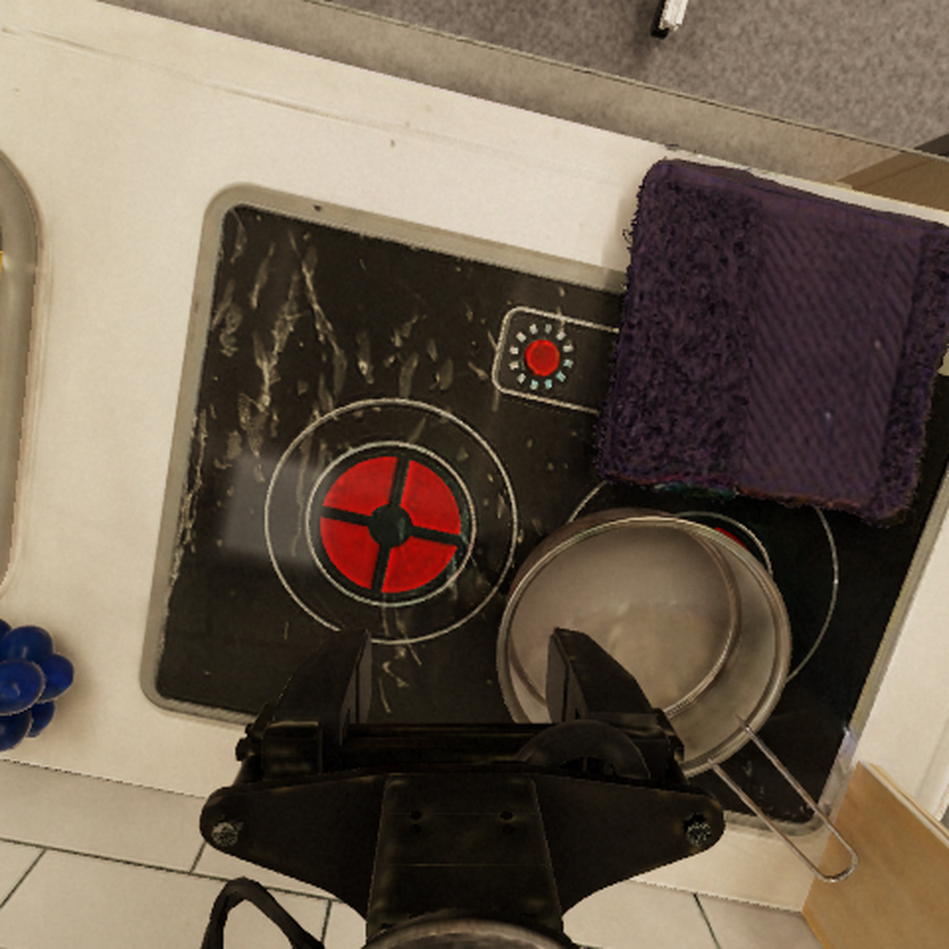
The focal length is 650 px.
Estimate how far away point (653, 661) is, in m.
0.245
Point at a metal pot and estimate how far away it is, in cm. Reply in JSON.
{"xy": [663, 570], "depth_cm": 23.8}
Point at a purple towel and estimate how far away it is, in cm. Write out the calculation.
Location: (766, 321)
Edge pixels: (621, 314), (936, 379)
Apparent span = √((936 − 621)² + (379 − 314)²) = 322 px
Actual span ≈ 10.6 cm
Distance from the camera = focal length × actual span / apparent span = 650 × 10.6 / 322 = 21.4 cm
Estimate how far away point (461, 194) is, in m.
0.218
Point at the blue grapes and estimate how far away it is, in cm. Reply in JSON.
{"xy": [8, 687], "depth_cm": 22.3}
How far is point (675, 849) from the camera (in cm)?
12.7
